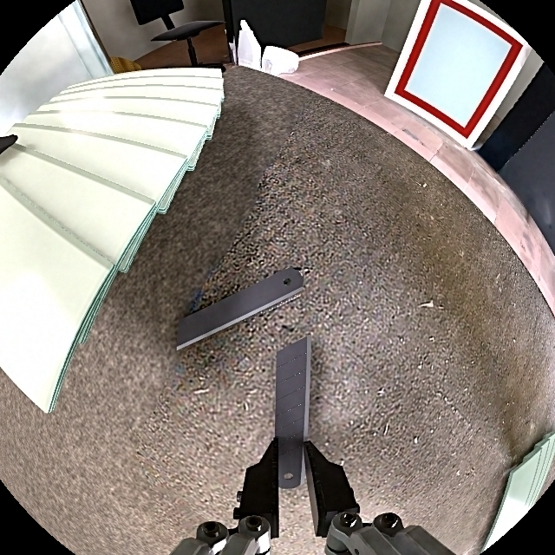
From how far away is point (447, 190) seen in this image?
0.187 meters

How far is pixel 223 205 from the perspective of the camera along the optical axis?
0.581 feet

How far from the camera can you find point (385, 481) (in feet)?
0.380

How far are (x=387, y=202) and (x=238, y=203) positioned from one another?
0.124 m

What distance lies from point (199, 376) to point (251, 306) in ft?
0.195

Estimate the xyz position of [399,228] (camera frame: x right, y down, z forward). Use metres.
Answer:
(0.099, -0.040, 0.172)

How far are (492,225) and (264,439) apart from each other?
295mm

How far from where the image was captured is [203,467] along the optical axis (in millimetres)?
121

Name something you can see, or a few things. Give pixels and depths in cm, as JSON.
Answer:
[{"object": "grey cutter blade", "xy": [296, 423], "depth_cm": 11.0}]

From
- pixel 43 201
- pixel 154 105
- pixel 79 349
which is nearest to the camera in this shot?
pixel 43 201

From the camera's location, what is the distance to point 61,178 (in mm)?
71

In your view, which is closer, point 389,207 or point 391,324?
point 391,324

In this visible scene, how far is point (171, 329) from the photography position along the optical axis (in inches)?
5.90

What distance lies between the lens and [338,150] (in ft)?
0.642

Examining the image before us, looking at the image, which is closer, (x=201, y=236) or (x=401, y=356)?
(x=401, y=356)

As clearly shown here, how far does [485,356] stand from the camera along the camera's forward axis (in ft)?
0.461

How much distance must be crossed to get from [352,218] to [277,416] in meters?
0.148

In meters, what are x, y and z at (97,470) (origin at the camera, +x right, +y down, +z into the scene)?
(-0.155, 0.166, 0.111)
